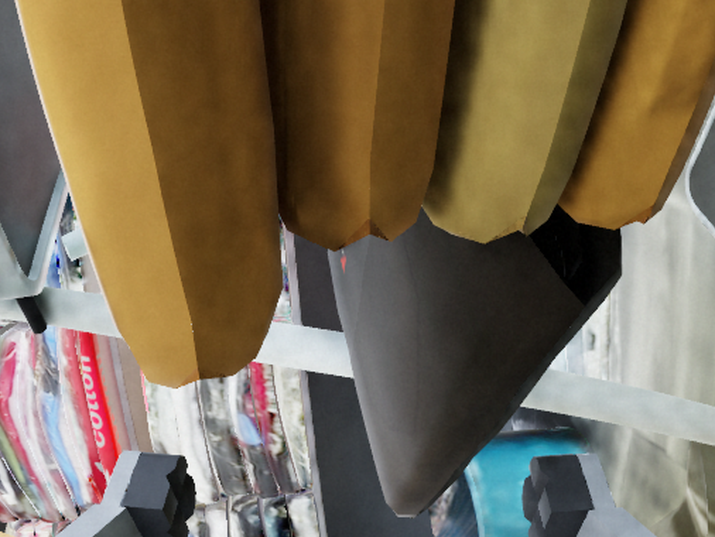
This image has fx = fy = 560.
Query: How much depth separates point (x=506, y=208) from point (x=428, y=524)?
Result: about 1212 mm
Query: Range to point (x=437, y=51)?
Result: about 60 mm
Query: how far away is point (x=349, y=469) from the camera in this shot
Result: about 1231 mm
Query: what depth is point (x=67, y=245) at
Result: about 352 mm
